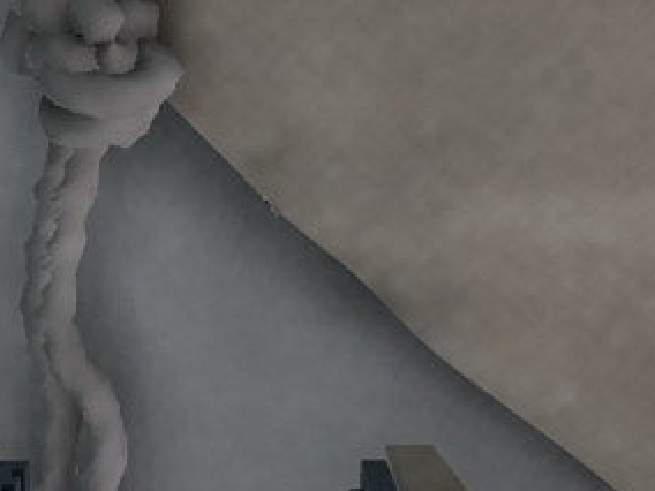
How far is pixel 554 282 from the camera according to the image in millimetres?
133

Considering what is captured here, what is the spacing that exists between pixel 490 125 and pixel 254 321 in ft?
0.134

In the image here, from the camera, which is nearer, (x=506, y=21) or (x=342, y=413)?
(x=506, y=21)

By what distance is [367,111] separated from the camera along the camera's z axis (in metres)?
0.123

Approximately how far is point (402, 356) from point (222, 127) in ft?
0.126

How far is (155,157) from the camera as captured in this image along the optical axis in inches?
5.96

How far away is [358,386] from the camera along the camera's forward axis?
0.151 metres

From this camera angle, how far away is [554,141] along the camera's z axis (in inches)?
4.94

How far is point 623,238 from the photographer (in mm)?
132

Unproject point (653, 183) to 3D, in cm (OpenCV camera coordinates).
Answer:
(3.1, -0.6, 12.9)

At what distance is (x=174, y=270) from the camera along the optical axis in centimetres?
15.2

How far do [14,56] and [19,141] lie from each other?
0.113 ft

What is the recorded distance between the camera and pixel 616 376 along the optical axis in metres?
0.135

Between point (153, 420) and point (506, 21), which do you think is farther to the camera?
point (153, 420)

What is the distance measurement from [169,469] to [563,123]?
0.204 ft

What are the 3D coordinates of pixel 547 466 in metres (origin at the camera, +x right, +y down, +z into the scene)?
(0.025, 0.025, 0.149)

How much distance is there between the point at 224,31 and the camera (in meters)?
0.119

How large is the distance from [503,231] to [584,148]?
11 millimetres

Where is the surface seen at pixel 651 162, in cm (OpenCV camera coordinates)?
(3.1, -0.8, 12.8)

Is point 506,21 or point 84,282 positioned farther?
point 84,282
